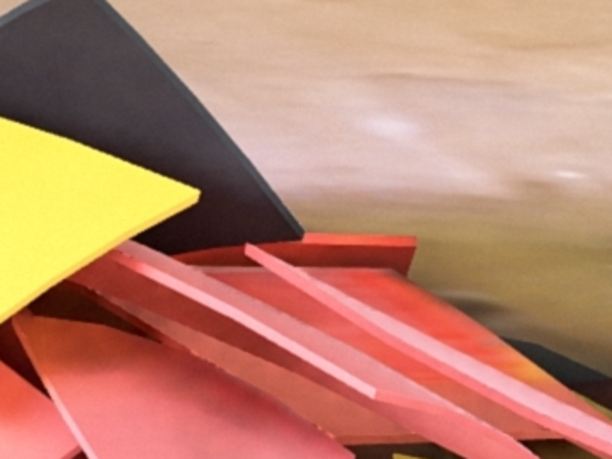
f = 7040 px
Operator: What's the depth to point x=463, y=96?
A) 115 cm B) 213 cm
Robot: A)
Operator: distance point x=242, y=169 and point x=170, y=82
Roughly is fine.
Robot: 2 cm
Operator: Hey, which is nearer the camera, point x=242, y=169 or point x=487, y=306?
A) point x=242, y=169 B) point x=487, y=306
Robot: A)
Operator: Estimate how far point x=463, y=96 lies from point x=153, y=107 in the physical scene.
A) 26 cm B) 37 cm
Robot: A)
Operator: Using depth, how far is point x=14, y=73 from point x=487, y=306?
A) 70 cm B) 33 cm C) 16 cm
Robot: C)
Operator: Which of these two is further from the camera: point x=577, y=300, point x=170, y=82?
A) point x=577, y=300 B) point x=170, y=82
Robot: A)
